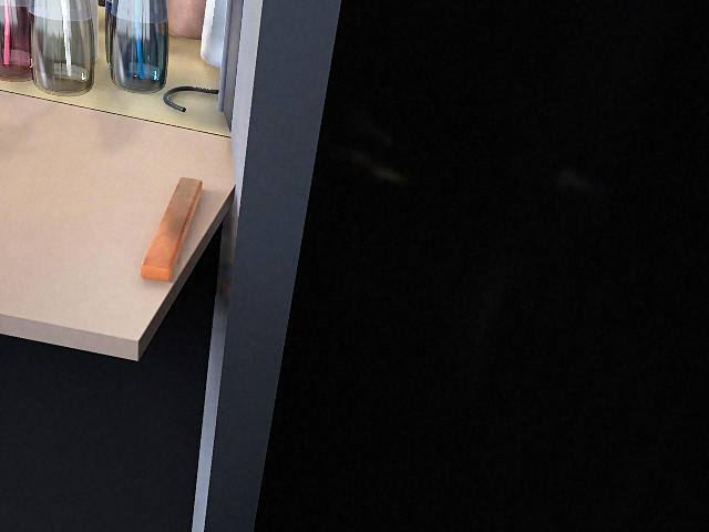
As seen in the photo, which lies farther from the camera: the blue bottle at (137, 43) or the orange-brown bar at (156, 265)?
the blue bottle
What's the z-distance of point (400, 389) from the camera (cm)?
101.2 centimetres
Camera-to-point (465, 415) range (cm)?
101.9 centimetres
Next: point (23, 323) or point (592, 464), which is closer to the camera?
point (23, 323)
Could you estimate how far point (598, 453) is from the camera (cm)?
103.3 centimetres
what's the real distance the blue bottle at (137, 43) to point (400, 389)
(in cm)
60.3 centimetres
